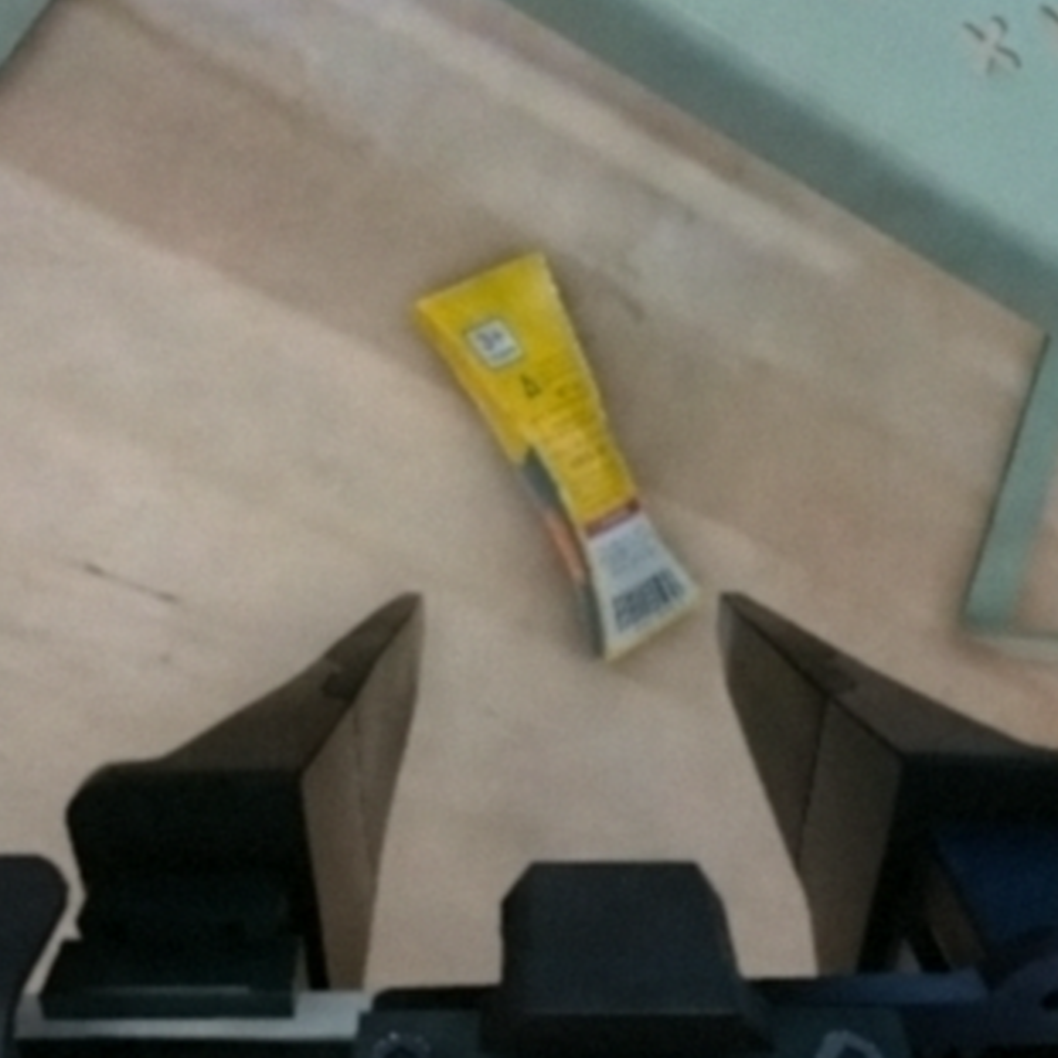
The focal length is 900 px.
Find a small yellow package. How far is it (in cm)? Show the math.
Pixel: (586, 505)
Edges: (473, 279), (658, 628)
Size in pixels = sqrt((658 - 473)^2 + (628 - 279)^2) = 395 px
Real size ≈ 9.8 cm
Depth = focal length * real size / size in pixels = 900 * 9.8 / 395 = 22.3 cm
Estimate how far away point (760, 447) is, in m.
0.25
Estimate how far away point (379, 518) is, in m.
0.22
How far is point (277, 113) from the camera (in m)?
0.23
